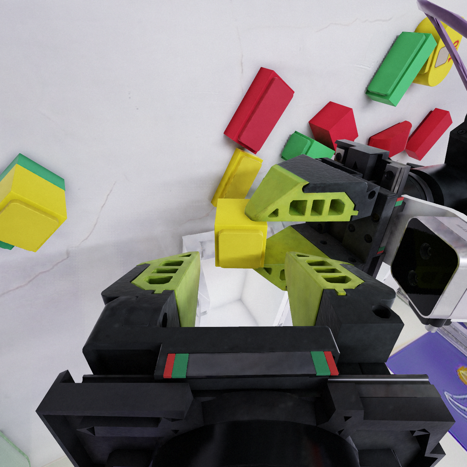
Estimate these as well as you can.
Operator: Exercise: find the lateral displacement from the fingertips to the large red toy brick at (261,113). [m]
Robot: 0.018 meters to the right.
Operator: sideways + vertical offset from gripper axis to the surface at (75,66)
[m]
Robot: 0.109 meters to the left, 0.100 meters up.
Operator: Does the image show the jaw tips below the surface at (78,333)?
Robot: No.
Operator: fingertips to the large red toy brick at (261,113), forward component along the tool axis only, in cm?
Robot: Approximately 12.0 centimeters.
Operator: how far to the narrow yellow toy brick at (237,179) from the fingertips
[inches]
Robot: Approximately 5.2 inches.
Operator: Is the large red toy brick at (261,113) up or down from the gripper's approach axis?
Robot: Up.
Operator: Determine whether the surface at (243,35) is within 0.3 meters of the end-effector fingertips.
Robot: Yes.
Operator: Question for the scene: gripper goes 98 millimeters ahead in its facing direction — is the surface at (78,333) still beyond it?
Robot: No.
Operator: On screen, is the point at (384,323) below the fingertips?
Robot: Yes.
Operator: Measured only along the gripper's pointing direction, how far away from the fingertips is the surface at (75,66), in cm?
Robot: Approximately 7.3 centimeters.
